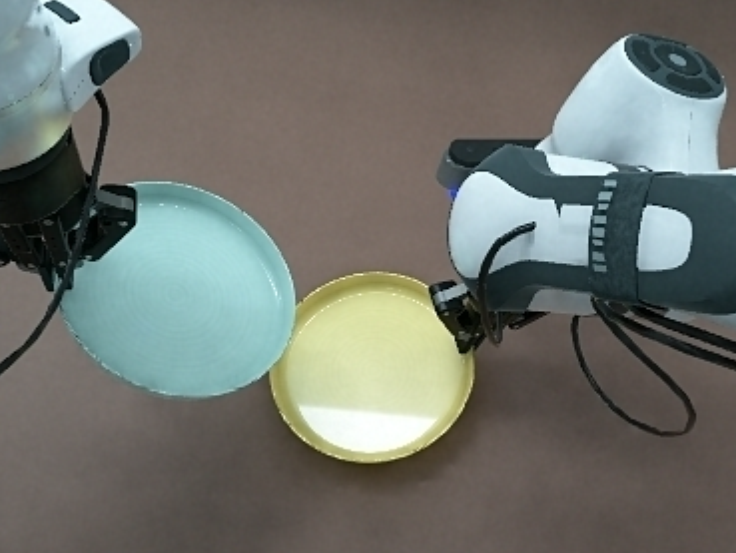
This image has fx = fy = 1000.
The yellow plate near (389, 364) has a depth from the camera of 35.8 inches.
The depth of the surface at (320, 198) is 40.4 inches.
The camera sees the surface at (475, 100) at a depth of 42.3 inches.
